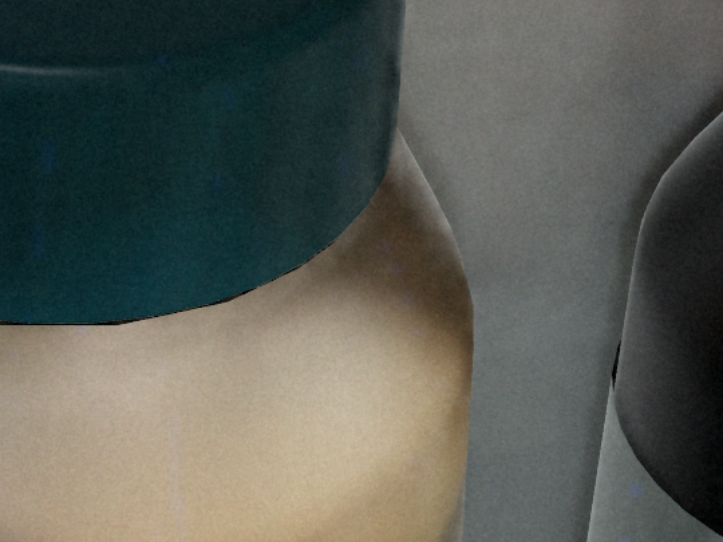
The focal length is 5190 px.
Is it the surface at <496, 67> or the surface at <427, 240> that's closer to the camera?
the surface at <427, 240>
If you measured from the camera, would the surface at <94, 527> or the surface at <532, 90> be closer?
the surface at <94, 527>
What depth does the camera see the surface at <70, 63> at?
around 44.3 centimeters
